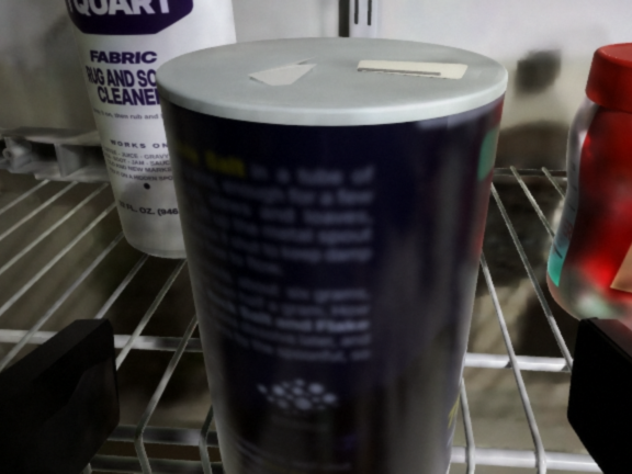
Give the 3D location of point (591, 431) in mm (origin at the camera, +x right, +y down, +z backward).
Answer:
(47, 33, -87)

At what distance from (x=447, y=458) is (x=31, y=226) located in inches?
20.78

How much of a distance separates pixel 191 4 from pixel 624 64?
0.631 ft

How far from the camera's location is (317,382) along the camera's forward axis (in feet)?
0.41

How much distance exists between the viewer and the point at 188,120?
0.11 metres

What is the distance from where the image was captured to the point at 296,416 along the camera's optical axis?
0.13 metres

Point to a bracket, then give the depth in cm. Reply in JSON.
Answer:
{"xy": [49, 148], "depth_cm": 45.5}

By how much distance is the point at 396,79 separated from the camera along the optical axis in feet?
0.38

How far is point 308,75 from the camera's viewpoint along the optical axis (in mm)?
120

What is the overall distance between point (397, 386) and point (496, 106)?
0.07 meters

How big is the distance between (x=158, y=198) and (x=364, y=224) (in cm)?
20.9

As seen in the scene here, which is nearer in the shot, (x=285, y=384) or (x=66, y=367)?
(x=66, y=367)

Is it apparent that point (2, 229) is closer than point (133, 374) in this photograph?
Yes

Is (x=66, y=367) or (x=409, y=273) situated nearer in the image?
(x=66, y=367)

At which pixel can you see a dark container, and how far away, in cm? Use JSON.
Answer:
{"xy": [373, 280], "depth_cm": 11.2}

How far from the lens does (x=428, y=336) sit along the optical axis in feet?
0.42

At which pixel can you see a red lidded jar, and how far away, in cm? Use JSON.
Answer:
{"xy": [610, 254], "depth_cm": 21.7}

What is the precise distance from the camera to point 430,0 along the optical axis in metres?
0.41

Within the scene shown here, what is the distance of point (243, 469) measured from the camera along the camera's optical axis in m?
0.16

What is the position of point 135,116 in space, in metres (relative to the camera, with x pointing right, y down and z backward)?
(-0.091, -0.061, -0.270)
